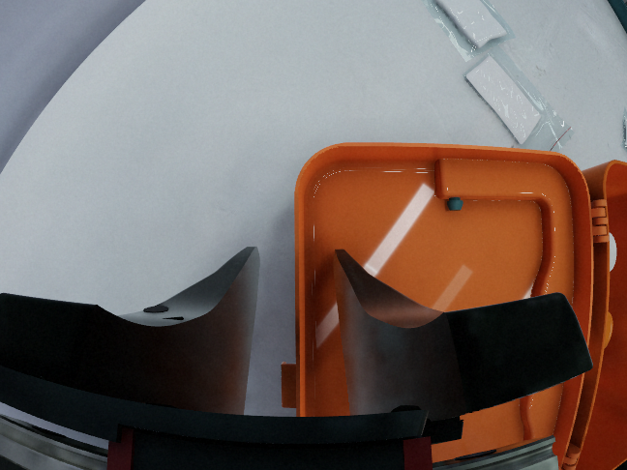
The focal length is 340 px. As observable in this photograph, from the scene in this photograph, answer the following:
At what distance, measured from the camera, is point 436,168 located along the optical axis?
6.31 inches

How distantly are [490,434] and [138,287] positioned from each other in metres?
0.253

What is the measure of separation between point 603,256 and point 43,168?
396mm

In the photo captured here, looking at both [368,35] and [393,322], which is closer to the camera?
[393,322]

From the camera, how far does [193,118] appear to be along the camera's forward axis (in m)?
0.232

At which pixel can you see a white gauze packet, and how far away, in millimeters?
(469, 18), 261 millimeters

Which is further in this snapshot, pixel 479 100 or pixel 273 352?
pixel 479 100

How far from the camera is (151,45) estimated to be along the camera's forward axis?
0.230 m

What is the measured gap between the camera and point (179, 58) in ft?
0.763

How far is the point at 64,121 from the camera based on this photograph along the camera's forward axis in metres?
0.216

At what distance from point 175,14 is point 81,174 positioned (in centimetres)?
16.1

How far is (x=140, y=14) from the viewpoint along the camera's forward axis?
9.04 inches

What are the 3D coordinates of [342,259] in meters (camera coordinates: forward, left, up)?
(0.130, -0.011, -0.010)

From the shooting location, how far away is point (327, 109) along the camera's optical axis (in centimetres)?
24.6

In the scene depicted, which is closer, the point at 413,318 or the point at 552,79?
the point at 413,318

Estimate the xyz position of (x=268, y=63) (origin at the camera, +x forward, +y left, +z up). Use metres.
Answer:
(0.242, 0.035, 0.137)

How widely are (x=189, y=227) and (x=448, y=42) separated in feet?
0.938

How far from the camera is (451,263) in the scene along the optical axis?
0.161 meters
